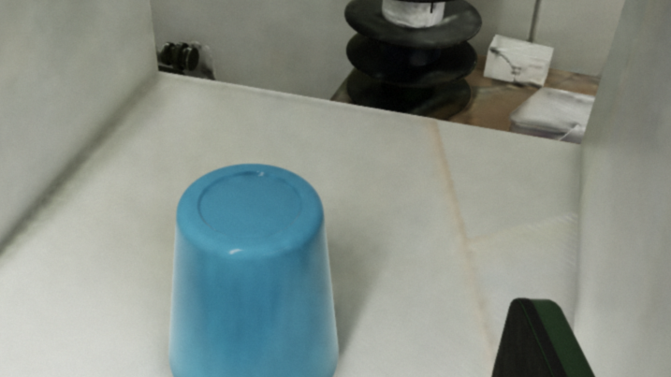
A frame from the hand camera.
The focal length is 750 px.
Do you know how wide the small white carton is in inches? Around 3.9 inches
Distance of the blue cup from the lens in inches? Around 11.5 inches
